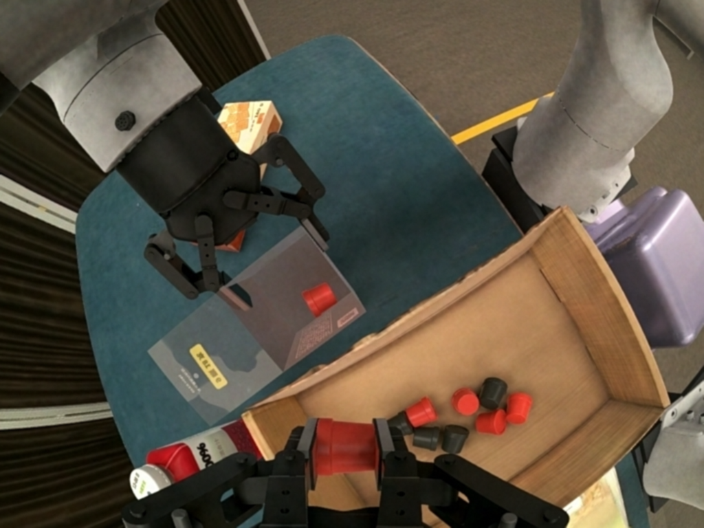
[request] How far is the red tapered container at (342, 445) away from the point at (474, 509)?
[reply] Around 66 millimeters.
[request] Estimate how far from the lens the red tapered container at (342, 445) is.
[reply] Around 125 millimeters.
[request] The point at (561, 126) is how far from the camera?
[reply] Around 259 millimeters.
[request] So how far away from us is the point at (415, 210) in this picture?
[reply] Around 393 millimeters.
[request] Estimate the camera's range to the point at (157, 449).
[reply] Around 223 millimeters.
